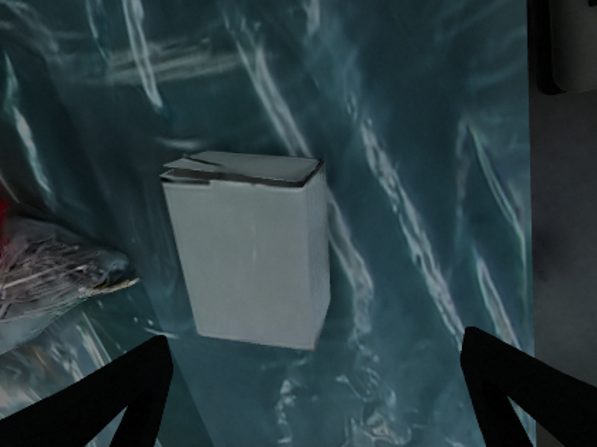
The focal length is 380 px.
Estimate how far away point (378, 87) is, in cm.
22.1
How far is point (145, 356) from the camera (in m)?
0.098
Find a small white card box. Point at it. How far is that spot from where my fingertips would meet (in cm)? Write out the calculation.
Where the fingertips would meet: at (316, 347), depth ≈ 11.5 cm
Small white card box: at (276, 229), depth ≈ 20.7 cm
Forward = object depth − fingertip depth = 20.7 − 11.5 = 9.2 cm
Right of the fingertips ≈ -2.2 cm
Down from the fingertips ≈ -3.5 cm
Total distance = √(forward² + right² + down²) = √(9.2² + (-2.2)² + (-3.5)²) = 10.1 cm
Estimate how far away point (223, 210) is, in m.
0.209
